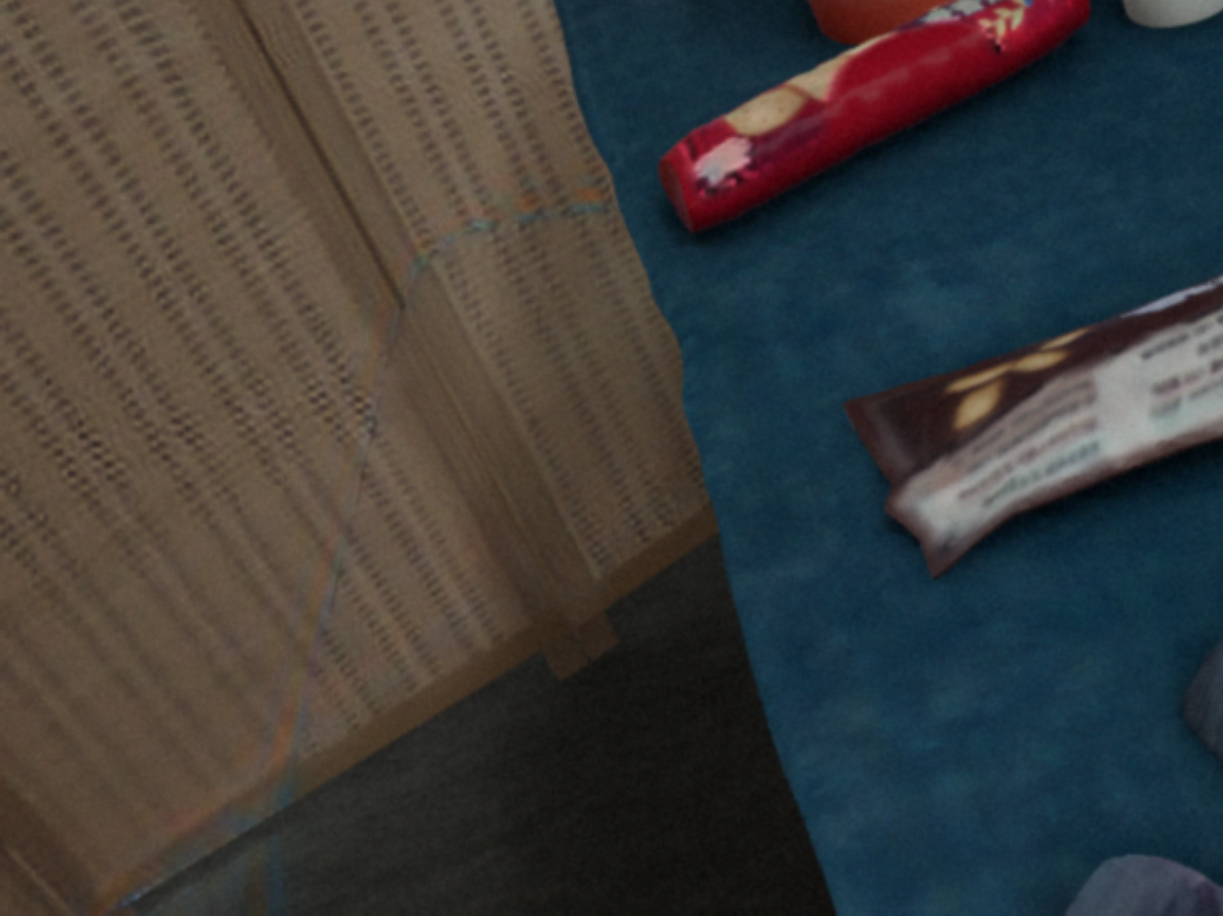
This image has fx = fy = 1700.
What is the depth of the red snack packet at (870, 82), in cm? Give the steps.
Real size ≈ 4.3 cm
Edge pixels: (853, 49), (897, 133)
Size in pixels = √((897 − 853)² + (133 − 49)²) = 95 px
Depth = focal length × real size / size in pixels = 1700 × 4.3 / 95 = 76.9 cm
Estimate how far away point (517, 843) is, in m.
1.524
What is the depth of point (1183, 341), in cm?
55.7
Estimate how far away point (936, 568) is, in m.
0.550
